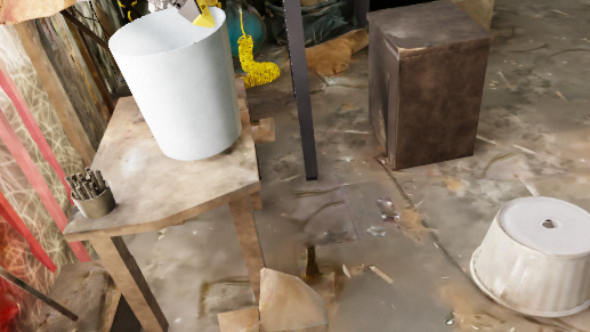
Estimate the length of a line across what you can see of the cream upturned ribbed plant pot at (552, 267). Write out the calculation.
Actual span ≈ 29.3 cm
Edges: (531, 316), (541, 196)
Span in the image = √((541 − 531)² + (316 − 196)²) = 120 px
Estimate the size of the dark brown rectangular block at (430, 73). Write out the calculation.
Actual span ≈ 52.7 cm
Edges: (429, 3), (433, 162)
Span in the image = √((433 − 429)² + (162 − 3)²) = 159 px
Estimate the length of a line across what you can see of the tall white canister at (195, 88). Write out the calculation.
Actual span ≈ 30.2 cm
Edges: (157, 11), (225, 149)
Span in the image = √((225 − 157)² + (149 − 11)²) = 154 px
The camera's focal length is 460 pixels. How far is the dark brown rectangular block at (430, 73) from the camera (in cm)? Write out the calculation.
Depth = focal length × actual span ÷ span in the image = 460 × 52.7 ÷ 159 = 152.5 cm
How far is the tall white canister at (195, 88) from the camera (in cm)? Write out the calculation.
Depth = focal length × actual span ÷ span in the image = 460 × 30.2 ÷ 154 = 90.2 cm
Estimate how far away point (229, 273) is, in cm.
127.1
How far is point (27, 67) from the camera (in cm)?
119.6
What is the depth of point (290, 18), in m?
1.198
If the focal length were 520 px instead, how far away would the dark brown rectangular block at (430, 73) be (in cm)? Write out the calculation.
Depth = focal length × actual span ÷ span in the image = 520 × 52.7 ÷ 159 = 172.4 cm
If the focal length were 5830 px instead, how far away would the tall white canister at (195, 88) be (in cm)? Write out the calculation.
Depth = focal length × actual span ÷ span in the image = 5830 × 30.2 ÷ 154 = 1143.3 cm
